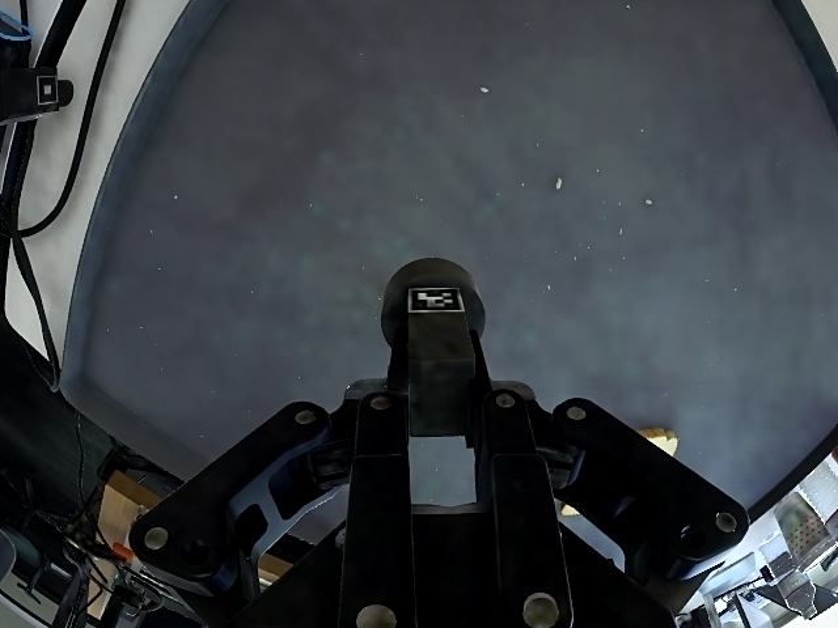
Q1. Quick check: fingertips to the dark rectangular block at (26, 92), along the approach axis, how far? Round it.
A1. 6 cm in the pointing direction.

Q2. At what distance from the camera does the black cable at (113, 29) appear? Round it.
A2. Looks like 16 cm.

Q3. Lateral offset, tool tip to the black cable at (113, 29)? Round it.
A3. Around 19 cm to the left.

